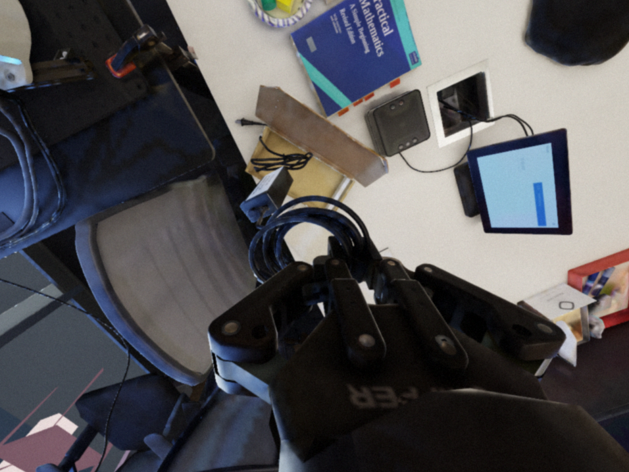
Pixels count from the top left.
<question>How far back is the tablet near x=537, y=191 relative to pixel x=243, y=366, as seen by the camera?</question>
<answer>About 45.4 centimeters.</answer>
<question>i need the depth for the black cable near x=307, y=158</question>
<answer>About 47.3 centimeters.</answer>
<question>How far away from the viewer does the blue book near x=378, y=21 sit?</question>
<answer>About 47.5 centimeters.</answer>
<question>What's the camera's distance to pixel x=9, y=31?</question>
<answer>About 32.9 centimeters.</answer>
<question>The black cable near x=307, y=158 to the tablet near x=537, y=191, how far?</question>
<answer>About 55.1 centimeters.</answer>
